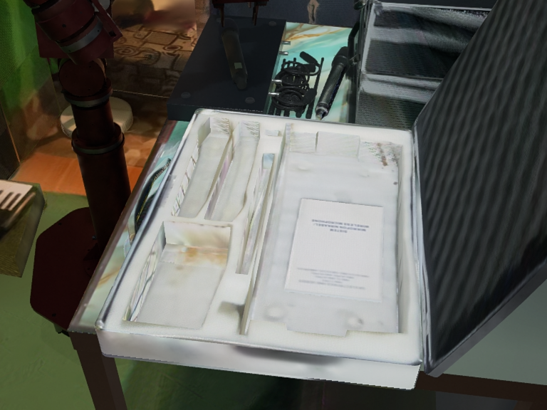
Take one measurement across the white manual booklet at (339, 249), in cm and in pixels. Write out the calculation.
Actual span ≈ 15.8 cm
Endpoints: (292, 244), (382, 254)
Apparent span = √((382 - 292)² + (254 - 244)²) = 91 px
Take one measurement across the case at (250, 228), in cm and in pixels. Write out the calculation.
Actual span ≈ 45.4 cm
Endpoints: (148, 217), (413, 246)
Apparent span = √((413 - 148)² + (246 - 217)²) = 267 px
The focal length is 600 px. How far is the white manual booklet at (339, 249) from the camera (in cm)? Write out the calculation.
Depth = focal length × actual span / apparent span = 600 × 15.8 / 91 = 104.2 cm
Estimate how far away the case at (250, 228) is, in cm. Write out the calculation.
Depth = focal length × actual span / apparent span = 600 × 45.4 / 267 = 102.0 cm
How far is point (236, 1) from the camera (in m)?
1.461
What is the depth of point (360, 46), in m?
1.459
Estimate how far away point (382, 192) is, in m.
1.194
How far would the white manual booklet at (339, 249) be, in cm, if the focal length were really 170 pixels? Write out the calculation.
Depth = focal length × actual span / apparent span = 170 × 15.8 / 91 = 29.5 cm
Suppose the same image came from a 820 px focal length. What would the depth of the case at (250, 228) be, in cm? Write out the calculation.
Depth = focal length × actual span / apparent span = 820 × 45.4 / 267 = 139.4 cm
